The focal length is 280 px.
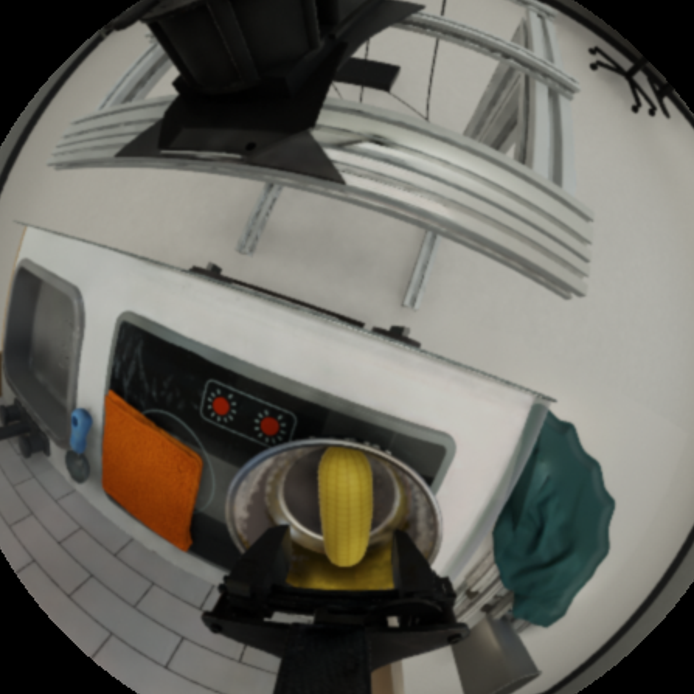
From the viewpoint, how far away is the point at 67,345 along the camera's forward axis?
0.242 metres

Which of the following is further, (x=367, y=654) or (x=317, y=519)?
(x=317, y=519)

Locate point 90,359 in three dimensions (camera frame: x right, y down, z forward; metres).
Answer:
(-0.234, 0.011, 0.183)

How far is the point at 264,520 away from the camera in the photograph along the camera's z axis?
0.157m

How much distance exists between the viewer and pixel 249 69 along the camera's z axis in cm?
8.7

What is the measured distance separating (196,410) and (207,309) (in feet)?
0.230

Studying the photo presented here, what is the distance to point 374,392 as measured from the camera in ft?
0.567

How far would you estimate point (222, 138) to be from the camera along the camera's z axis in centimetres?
11.5

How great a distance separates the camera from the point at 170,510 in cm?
17.0

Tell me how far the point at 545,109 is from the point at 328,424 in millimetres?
301

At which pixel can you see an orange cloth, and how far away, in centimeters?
(152, 464), 17.0 centimeters

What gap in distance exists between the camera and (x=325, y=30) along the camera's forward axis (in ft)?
0.305

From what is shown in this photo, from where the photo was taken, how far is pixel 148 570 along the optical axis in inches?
6.26

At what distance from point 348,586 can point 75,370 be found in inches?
11.53

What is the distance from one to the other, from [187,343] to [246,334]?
4.5cm

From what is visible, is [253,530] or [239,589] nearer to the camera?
[239,589]

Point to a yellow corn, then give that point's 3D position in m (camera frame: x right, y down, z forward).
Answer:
[337, 514], at (-0.006, 0.093, 0.137)

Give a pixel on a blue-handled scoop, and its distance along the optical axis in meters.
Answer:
(84, 419), 0.170 meters

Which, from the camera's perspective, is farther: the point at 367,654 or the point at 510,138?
the point at 510,138

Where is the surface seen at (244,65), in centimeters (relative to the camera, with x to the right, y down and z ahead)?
(-5.3, -14.0, 8.4)
